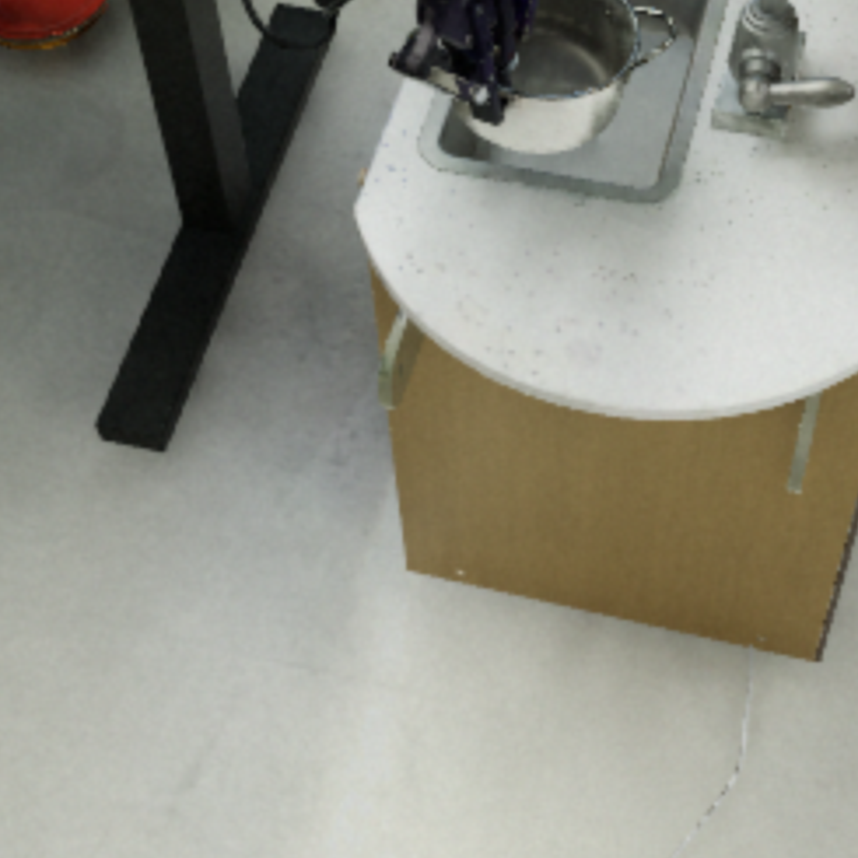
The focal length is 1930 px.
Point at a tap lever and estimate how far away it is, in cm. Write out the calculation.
Location: (765, 82)
Edge pixels: (739, 85), (853, 85)
Apparent size = 853 - 739 = 114 px
Actual size ~ 7.5 cm
Distance from the camera = focal length * actual size / apparent size = 1930 * 7.5 / 114 = 127.0 cm
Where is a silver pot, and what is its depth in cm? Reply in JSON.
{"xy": [565, 50], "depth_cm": 132.4}
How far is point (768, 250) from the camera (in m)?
1.291
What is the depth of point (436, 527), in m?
1.743
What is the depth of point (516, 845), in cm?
168.5
